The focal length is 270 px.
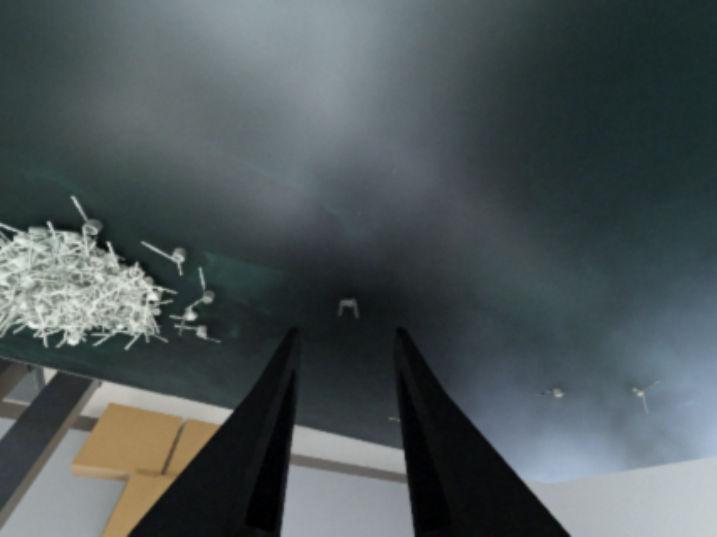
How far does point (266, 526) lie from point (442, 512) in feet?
0.185

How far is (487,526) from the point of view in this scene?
0.167 ft

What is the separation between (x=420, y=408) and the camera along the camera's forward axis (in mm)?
80

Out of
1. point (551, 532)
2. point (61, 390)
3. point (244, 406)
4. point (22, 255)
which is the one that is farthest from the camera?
point (61, 390)

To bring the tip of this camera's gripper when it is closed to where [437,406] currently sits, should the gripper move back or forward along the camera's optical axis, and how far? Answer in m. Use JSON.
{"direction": "back", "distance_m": 0.039}

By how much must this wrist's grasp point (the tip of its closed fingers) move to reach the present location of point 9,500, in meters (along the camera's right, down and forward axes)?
(-0.396, 0.239, 0.171)

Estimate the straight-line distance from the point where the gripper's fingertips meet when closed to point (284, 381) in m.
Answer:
0.034

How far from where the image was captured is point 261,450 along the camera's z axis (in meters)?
0.066

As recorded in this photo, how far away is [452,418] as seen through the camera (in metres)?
0.072

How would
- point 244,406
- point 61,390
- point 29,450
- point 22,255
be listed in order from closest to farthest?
1. point 244,406
2. point 22,255
3. point 29,450
4. point 61,390

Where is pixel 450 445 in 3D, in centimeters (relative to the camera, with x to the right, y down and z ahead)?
(2.1, 4.3, 6.5)

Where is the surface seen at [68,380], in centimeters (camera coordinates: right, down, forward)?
(-42.4, 16.6, 36.9)

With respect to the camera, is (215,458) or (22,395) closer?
(215,458)

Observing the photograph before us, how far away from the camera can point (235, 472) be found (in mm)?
57

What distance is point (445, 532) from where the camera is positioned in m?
0.064

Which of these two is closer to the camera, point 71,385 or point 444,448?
point 444,448

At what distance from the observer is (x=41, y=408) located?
0.337 metres

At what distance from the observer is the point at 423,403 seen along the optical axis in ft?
0.250

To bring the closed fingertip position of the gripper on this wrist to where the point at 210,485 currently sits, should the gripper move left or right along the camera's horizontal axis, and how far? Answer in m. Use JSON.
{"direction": "left", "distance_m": 0.025}

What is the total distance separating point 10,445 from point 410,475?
51.2 cm

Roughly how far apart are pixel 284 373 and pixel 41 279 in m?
0.110

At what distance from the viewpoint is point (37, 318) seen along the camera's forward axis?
119mm

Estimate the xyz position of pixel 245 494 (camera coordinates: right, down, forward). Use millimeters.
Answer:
(-25, 50, 58)
